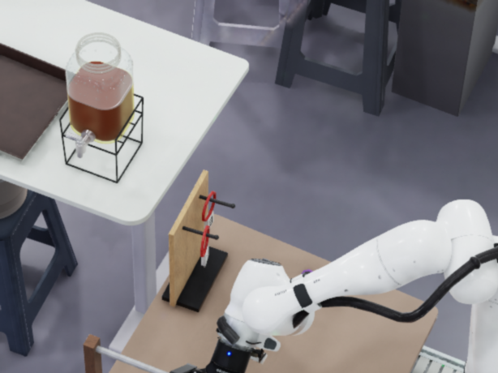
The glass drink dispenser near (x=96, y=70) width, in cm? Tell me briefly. Best guess: 15 cm.
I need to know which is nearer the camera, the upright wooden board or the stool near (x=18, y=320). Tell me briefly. It looks like the upright wooden board is nearer.
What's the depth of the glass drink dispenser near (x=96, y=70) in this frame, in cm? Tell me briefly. Looks like 438 cm.
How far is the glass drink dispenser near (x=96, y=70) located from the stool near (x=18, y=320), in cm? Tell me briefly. Around 113 cm.
